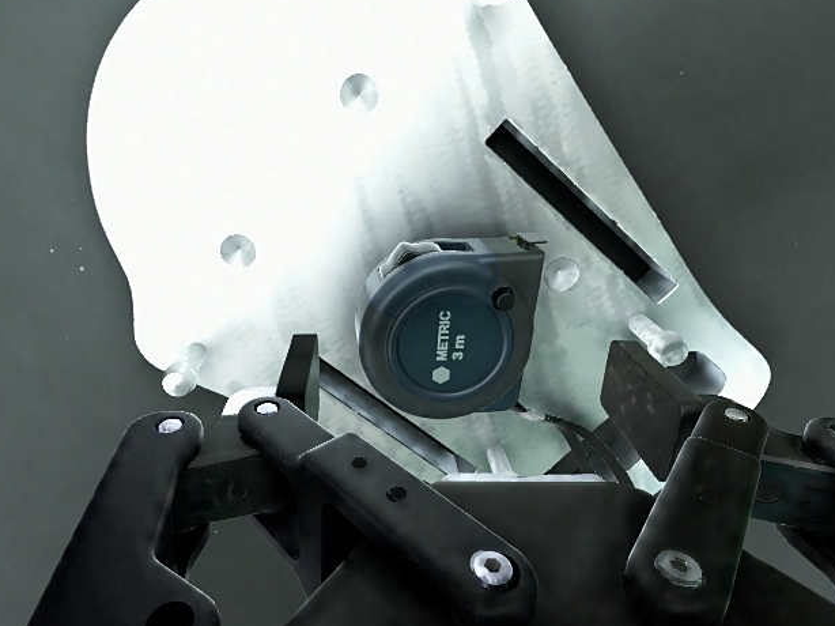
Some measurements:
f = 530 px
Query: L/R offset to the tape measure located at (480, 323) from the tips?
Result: Maybe 0.9 centimetres to the right.
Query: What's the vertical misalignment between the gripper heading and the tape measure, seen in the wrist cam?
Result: Go 0.5 centimetres up.
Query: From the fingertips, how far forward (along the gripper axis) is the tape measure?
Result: Roughly 0.5 centimetres ahead of the tips.
